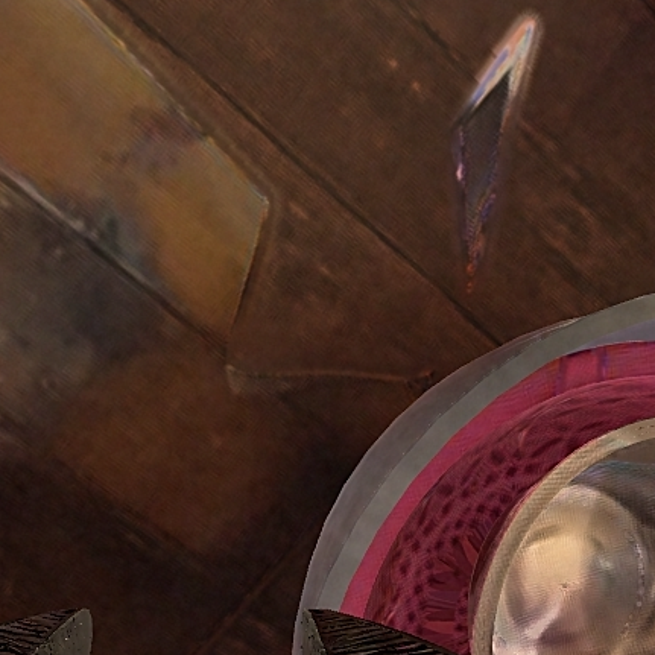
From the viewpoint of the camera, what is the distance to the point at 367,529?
0.849ft

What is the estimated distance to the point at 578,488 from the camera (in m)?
0.405

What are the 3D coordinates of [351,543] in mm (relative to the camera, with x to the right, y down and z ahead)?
(8, 69, 258)

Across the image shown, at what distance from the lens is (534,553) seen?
1.333ft

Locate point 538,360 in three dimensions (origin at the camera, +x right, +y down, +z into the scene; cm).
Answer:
(6.7, 1.2, 27.0)

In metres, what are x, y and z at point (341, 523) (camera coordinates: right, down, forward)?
(0.005, 0.070, 0.289)

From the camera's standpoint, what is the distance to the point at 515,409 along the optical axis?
315 millimetres

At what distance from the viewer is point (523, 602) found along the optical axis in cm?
40.4

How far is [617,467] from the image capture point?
39.1 cm

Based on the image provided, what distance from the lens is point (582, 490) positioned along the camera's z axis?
16.02 inches

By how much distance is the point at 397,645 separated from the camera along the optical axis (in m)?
0.154

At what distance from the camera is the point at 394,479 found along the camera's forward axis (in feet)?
0.852
